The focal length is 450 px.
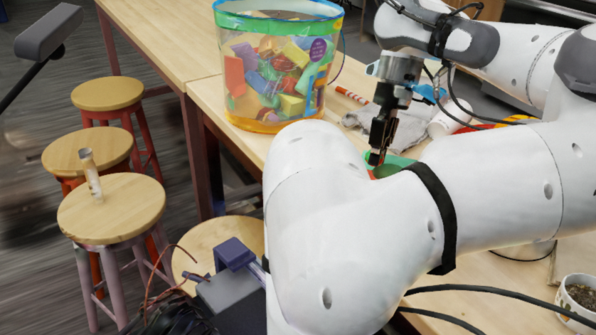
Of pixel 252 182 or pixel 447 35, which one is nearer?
pixel 447 35

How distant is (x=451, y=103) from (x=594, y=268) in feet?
1.712

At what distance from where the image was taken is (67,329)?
1770 mm

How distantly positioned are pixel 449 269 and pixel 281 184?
0.525ft

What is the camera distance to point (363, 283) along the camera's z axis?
318mm

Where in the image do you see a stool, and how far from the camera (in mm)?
(125, 225), 1342 mm

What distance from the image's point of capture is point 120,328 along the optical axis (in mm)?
1511

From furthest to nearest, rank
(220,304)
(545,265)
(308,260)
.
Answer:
(545,265)
(220,304)
(308,260)

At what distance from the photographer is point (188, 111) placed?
158.8 centimetres

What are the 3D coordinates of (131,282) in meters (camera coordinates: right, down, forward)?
(-0.743, 0.513, 1.978)

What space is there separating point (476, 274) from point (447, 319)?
1.606 feet

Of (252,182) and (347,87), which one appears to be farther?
(252,182)

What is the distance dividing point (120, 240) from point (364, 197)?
1134 mm

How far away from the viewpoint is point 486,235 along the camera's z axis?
15.23 inches

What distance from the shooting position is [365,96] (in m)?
1.370

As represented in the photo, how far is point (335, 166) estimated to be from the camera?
40.4 centimetres

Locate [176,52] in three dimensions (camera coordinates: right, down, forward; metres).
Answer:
(-0.455, -0.430, 1.665)

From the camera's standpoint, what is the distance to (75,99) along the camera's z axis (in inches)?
78.68
